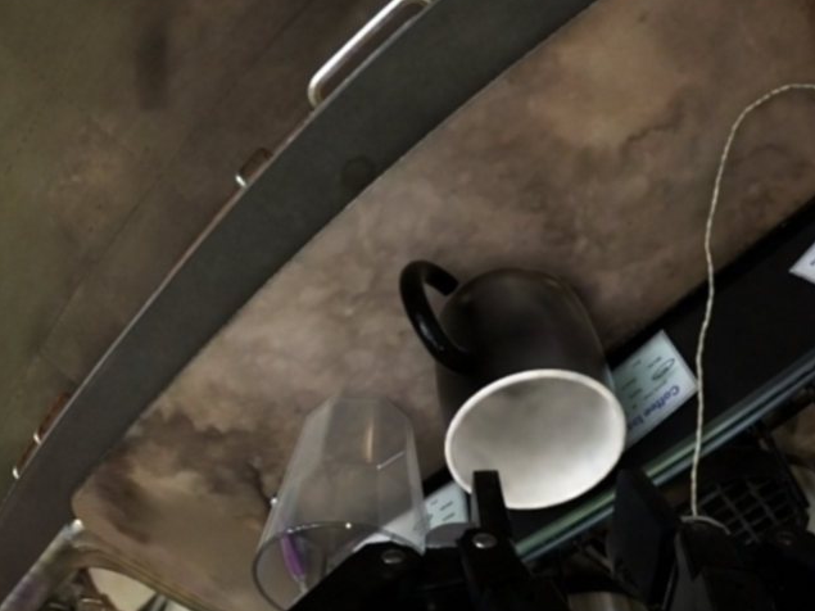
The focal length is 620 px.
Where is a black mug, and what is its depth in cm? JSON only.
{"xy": [552, 442], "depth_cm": 32.5}
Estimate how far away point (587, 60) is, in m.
0.264
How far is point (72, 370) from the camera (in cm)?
136.2
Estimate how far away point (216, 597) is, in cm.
49.3
